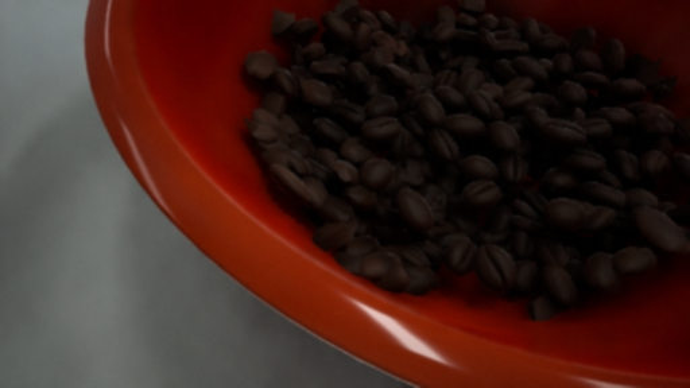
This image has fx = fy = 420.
camera distance: the spot at (438, 61) less than the spot at (294, 132)?
No.
For the spot at (243, 165) and the coffee bean @ (530, 70), which is farther from the camera?
The coffee bean @ (530, 70).
How far from the camera would you say the spot at (379, 165) is? In inches, please. No need to be exact.
It's 4 in away.
What distance is the spot at (263, 341) from the camera at? In inches, please. No need to be exact.
4 in or so.
Camera-to-spot at (139, 204) range? In inches, please. No need to be exact.
Roughly 5 in from the viewpoint.
How far is the spot at (212, 73) from where the picture was taken? In inches, please. No need to be exact.
4 in from the camera.
Using depth, how far is the spot at (212, 73) from the coffee bean @ (530, 70)? In inches, please. No need to be exact.
About 4 in.
Could you tell me how far apart the spot at (379, 165) and the spot at (294, 132) really are? In inches, please. No need to be exact.
Around 1 in.
